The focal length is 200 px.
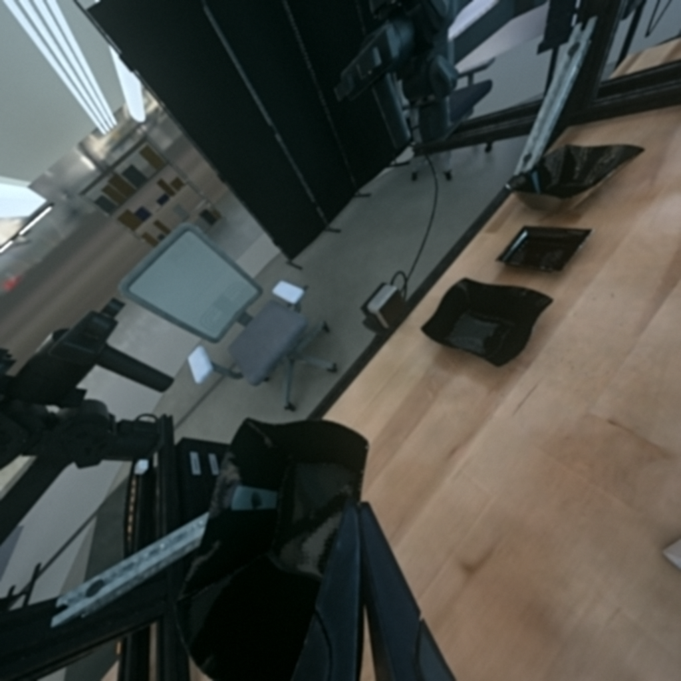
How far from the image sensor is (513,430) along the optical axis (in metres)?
0.179

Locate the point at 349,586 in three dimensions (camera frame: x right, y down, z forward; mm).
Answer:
(2, 67, 56)

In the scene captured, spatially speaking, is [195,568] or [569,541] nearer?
[195,568]

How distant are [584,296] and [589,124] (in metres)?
0.333

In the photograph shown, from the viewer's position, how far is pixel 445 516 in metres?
0.172

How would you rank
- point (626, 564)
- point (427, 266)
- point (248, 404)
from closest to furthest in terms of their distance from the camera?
point (626, 564)
point (427, 266)
point (248, 404)

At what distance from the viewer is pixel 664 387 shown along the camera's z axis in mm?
152

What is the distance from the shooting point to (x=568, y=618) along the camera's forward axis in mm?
125

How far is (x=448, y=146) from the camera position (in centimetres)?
46.1

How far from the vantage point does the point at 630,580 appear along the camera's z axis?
122mm

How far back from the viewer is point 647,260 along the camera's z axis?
0.640ft

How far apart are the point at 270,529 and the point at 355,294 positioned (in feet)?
4.910

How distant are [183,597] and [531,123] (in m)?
0.681

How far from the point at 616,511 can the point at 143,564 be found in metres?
0.403

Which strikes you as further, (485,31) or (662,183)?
(485,31)

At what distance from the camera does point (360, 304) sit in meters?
1.455

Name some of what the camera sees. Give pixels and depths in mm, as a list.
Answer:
- black dish (567, 187): 273 mm

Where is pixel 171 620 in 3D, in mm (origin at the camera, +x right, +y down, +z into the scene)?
(-179, 298, 218)
